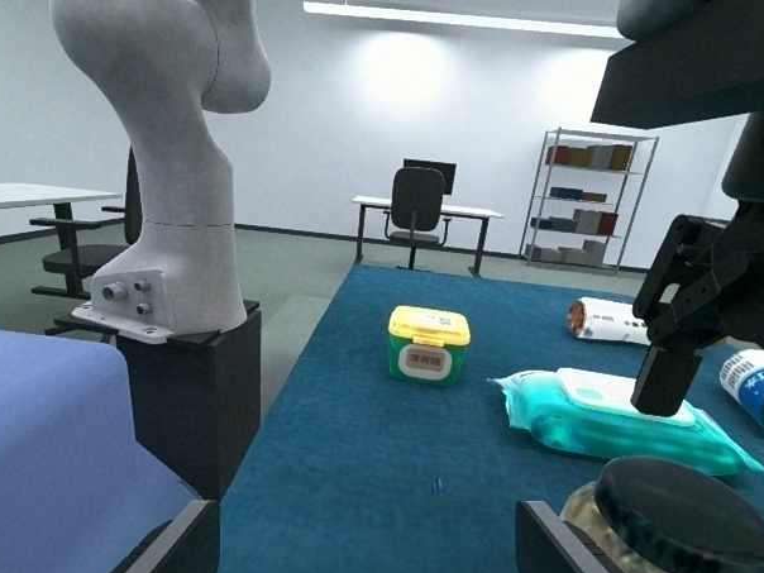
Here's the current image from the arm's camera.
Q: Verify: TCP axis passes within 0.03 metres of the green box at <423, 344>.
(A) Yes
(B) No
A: B
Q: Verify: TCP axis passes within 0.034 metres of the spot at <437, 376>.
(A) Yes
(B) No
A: B
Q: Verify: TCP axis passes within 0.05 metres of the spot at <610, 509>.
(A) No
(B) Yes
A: A
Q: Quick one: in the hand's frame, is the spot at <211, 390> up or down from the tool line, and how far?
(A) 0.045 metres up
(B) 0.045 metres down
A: B
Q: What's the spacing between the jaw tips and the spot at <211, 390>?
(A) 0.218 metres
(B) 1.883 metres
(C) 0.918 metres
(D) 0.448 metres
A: D
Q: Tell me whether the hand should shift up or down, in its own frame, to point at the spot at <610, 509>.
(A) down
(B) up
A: A
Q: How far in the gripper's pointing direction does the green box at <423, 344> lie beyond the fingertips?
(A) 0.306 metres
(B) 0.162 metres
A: A
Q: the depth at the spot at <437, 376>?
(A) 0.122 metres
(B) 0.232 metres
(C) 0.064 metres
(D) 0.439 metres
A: D
